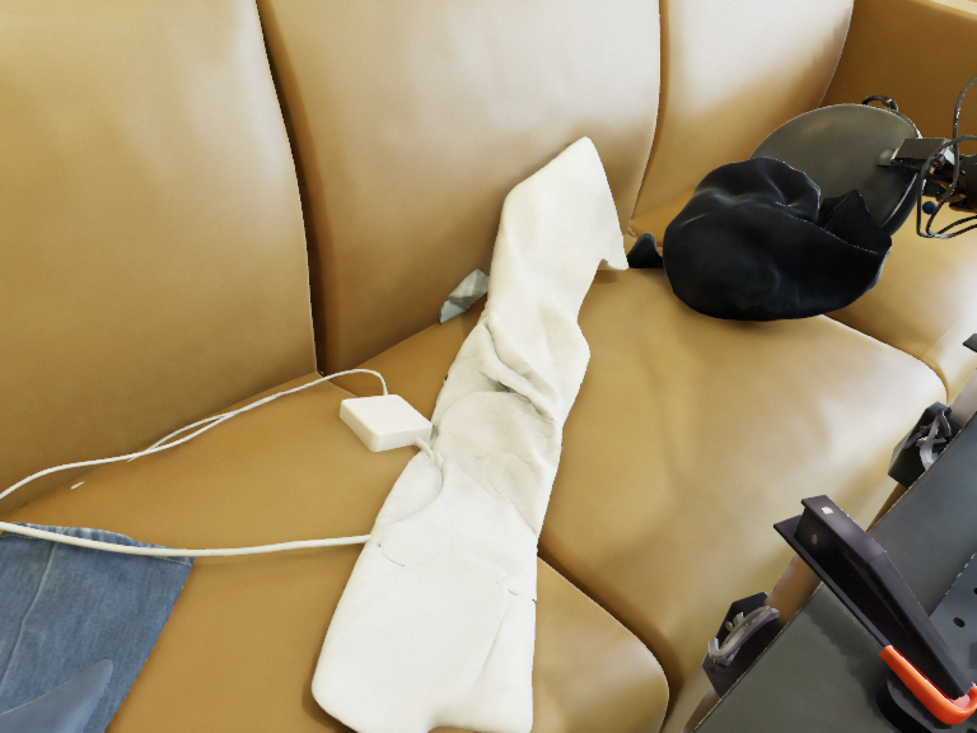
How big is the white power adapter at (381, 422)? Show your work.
Physical size ≈ 8.0 cm
Opposite edges: (349, 426), (425, 418)
Size in the image = √((425 - 349)² + (426 - 418)²) = 76 px
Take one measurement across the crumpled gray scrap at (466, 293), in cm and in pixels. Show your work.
Physical size ≈ 8.5 cm
Opposite edges: (438, 322), (485, 275)
Size in the image = √((485 - 438)² + (322 - 275)²) = 66 px
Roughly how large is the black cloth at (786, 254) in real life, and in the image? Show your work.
Physical size ≈ 24.5 cm
Opposite edges: (679, 213), (872, 287)
Size in the image = √((872 - 679)² + (287 - 213)²) = 207 px
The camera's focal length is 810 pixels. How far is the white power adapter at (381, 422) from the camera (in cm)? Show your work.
Depth = focal length · physical size / size in the image = 810 · 8.0 / 76 = 85.3 cm
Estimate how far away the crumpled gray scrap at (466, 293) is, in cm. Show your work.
Depth = focal length · physical size / size in the image = 810 · 8.5 / 66 = 104.3 cm
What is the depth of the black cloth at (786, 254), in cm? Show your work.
Depth = focal length · physical size / size in the image = 810 · 24.5 / 207 = 95.9 cm
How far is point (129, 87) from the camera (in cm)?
65.8
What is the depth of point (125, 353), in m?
0.722
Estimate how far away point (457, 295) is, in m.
1.012
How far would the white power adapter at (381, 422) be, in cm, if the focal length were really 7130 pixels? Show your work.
Depth = focal length · physical size / size in the image = 7130 · 8.0 / 76 = 750.5 cm
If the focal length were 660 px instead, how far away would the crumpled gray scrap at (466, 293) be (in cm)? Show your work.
Depth = focal length · physical size / size in the image = 660 · 8.5 / 66 = 85.0 cm
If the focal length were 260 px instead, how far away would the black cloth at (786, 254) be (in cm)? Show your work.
Depth = focal length · physical size / size in the image = 260 · 24.5 / 207 = 30.8 cm
